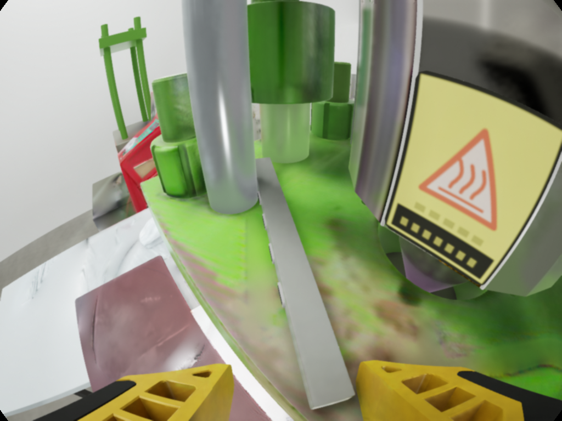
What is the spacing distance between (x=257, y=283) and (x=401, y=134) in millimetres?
93

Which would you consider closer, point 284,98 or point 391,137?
point 391,137

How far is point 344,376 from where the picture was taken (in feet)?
0.22

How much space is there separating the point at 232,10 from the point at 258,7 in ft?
0.18

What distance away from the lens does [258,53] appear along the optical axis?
0.482ft

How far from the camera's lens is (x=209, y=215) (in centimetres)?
16.0

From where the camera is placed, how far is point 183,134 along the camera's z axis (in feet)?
0.51

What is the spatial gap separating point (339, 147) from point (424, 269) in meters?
0.17

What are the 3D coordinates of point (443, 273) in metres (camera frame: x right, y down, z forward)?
(0.091, 0.035, 0.108)

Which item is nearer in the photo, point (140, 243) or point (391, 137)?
point (391, 137)

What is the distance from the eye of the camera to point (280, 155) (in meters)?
0.22

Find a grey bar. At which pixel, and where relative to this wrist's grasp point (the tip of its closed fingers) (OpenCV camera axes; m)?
[304,319], offset (0.004, -0.016, 0.016)

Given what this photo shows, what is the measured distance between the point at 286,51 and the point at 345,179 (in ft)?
0.37

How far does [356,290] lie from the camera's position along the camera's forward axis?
0.361ft

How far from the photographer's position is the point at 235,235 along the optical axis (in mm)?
144

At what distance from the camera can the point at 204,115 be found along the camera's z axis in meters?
0.12

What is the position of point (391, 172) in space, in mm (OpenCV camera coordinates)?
(37, -13, 73)
